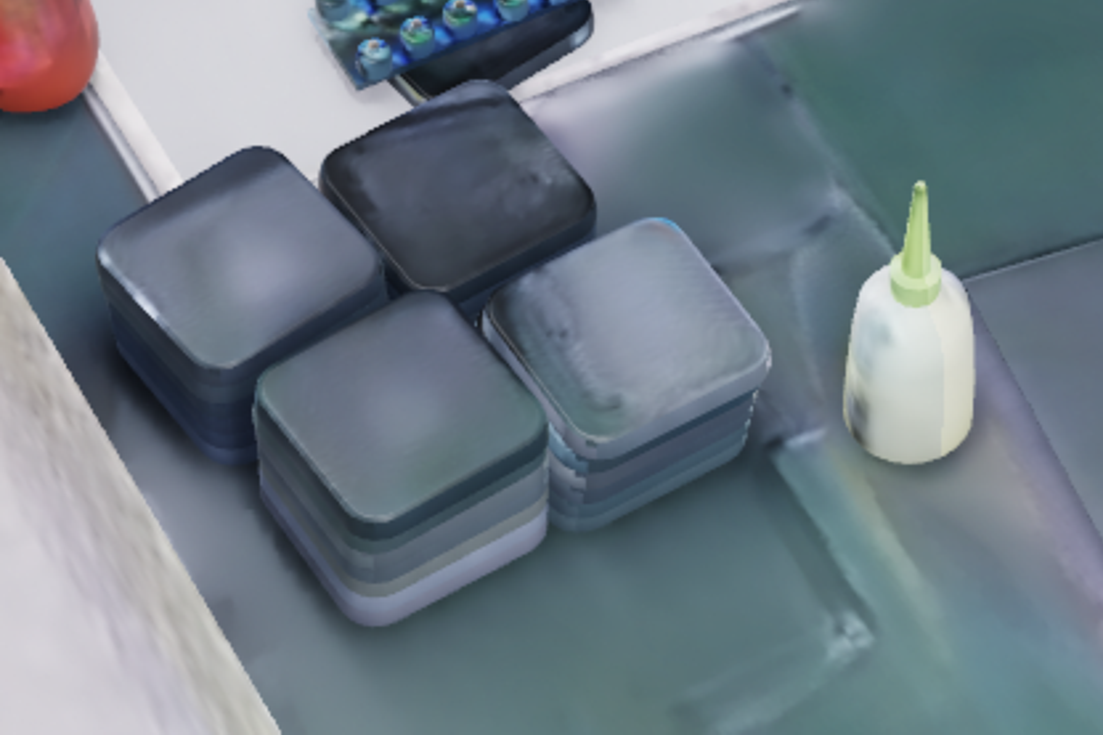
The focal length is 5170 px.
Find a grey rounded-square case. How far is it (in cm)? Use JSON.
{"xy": [351, 428], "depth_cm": 257.9}
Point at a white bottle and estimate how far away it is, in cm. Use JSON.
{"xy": [892, 415], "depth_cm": 265.6}
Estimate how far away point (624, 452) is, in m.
2.605
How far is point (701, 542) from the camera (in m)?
2.650
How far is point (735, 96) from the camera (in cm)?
285.2
